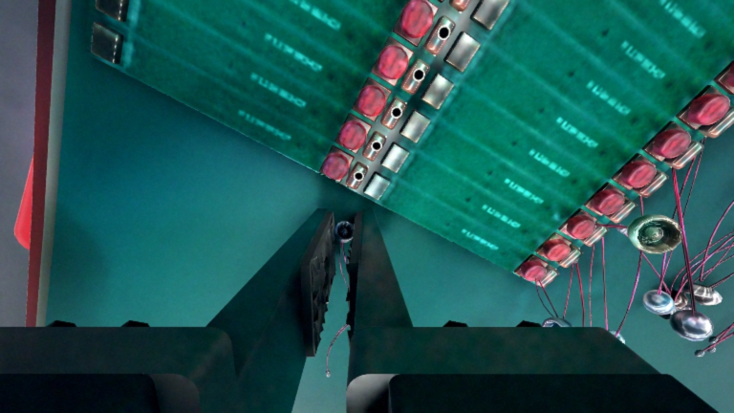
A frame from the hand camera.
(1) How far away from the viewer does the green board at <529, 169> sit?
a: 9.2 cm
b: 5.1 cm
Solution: a
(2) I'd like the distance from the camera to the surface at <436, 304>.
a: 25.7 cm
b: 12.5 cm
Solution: b
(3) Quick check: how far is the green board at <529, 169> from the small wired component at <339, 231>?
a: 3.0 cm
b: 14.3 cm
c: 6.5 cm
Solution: c
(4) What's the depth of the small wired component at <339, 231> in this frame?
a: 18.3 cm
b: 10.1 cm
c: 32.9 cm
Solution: b
